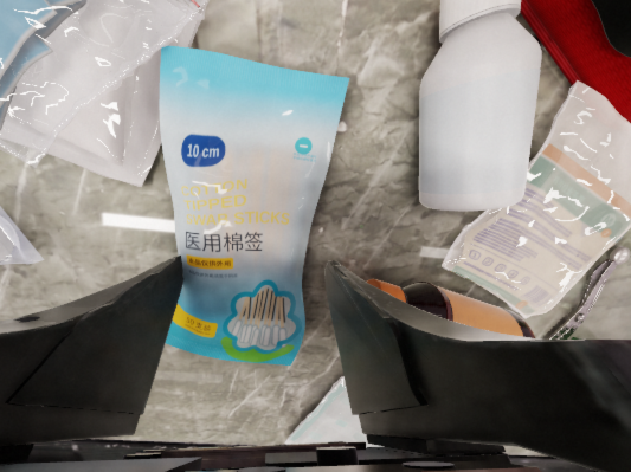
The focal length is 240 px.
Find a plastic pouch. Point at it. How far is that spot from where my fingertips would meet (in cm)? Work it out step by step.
Where the fingertips would meet: pixel (253, 254), depth ≈ 13.6 cm
Plastic pouch: pixel (245, 193), depth ≈ 12.5 cm
Ahead = object depth - fingertip depth = 12.5 - 13.6 = -1.1 cm
Right of the fingertips ≈ -0.3 cm
Down from the fingertips ≈ -3.2 cm
Distance = √(ahead² + right² + down²) = √((-1.1)² + (-0.3)² + (-3.2)²) = 3.4 cm
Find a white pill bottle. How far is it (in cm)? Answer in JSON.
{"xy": [490, 92], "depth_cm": 9.9}
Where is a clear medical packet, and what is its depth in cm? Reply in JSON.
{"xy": [588, 208], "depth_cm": 14.3}
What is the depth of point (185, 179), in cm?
12.3
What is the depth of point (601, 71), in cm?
12.4
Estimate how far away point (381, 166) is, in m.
0.147
